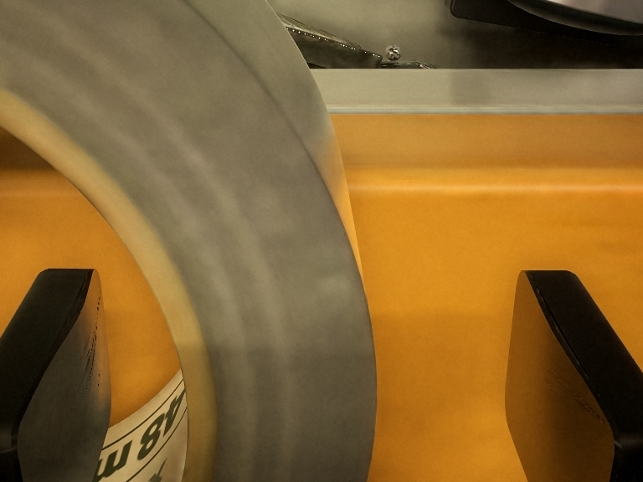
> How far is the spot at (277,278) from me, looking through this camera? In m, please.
0.092 m
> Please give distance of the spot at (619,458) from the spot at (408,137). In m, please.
0.084 m
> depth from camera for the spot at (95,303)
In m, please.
0.113 m
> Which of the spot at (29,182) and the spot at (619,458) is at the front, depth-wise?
The spot at (619,458)
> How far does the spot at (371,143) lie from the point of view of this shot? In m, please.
0.155 m
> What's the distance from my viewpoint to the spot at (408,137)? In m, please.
0.158 m
